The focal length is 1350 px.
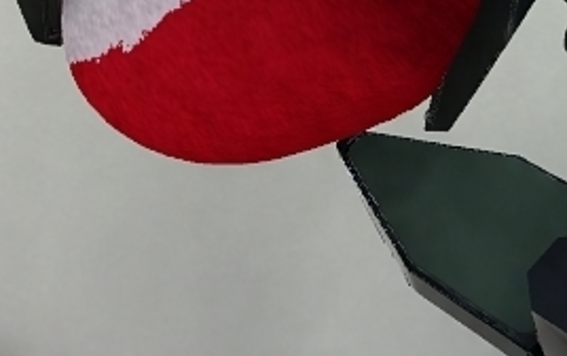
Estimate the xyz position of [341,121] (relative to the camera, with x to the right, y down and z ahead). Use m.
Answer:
(0.008, -0.007, 0.181)

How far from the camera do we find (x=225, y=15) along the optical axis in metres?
0.177

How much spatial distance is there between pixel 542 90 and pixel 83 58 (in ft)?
0.593

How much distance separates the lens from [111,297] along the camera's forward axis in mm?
322

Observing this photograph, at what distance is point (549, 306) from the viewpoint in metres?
0.140

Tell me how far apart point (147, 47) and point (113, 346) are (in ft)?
0.478

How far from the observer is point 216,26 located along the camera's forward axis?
0.177 metres

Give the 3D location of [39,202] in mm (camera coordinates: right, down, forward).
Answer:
(-61, 6, 335)

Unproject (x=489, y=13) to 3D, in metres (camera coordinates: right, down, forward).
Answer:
(0.028, -0.022, 0.187)

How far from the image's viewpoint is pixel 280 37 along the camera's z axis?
17.4 centimetres

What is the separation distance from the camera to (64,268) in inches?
12.83

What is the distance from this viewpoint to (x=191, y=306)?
32.1 cm

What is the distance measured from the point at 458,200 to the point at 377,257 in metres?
0.104

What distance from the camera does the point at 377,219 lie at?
227 mm

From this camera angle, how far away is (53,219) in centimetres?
33.2
